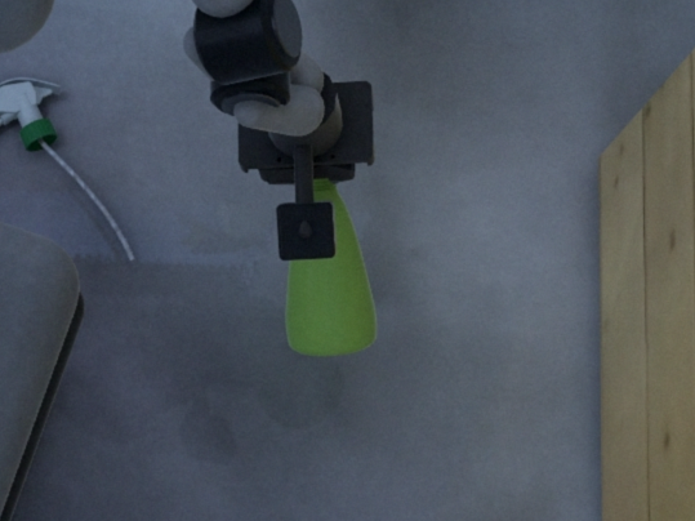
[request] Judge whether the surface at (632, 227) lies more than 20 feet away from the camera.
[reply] No.
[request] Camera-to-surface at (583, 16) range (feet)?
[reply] Roughly 8.5 feet.
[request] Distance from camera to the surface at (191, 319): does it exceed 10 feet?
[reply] No.
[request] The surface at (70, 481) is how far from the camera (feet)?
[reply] Its depth is about 7.6 feet.
